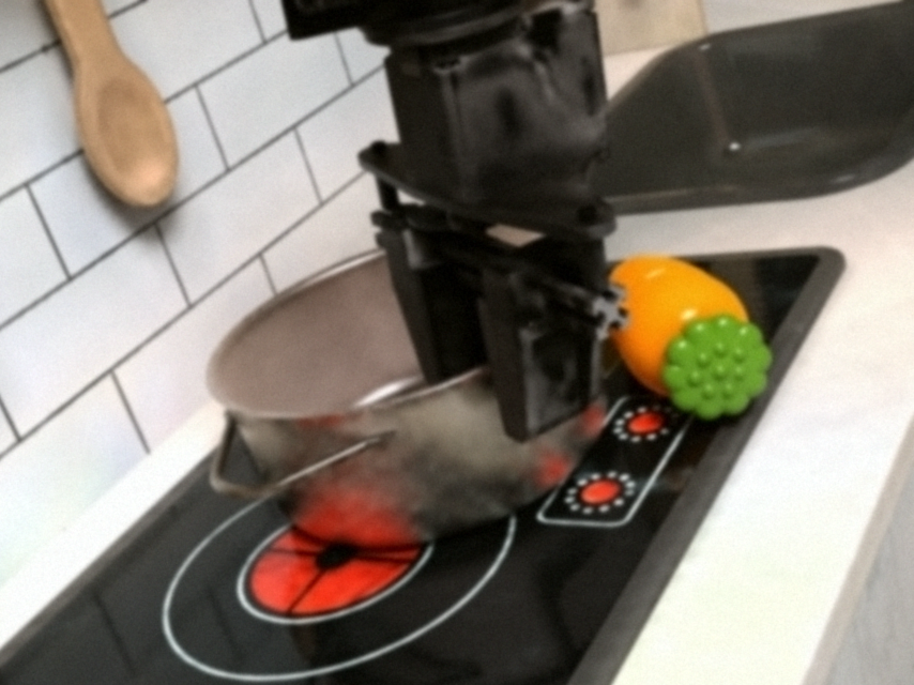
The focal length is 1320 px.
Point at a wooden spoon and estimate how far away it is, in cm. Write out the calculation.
Position in the image: (131, 120)
Edges: (73, 110), (154, 87)
Size in pixels = √((154 - 73)² + (110 - 87)²) = 84 px
Actual size ≈ 3.1 cm
Distance = focal length × actual size / size in pixels = 1320 × 3.1 / 84 = 48.7 cm
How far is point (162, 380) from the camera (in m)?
0.514
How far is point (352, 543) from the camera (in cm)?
38.3
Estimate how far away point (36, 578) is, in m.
0.448
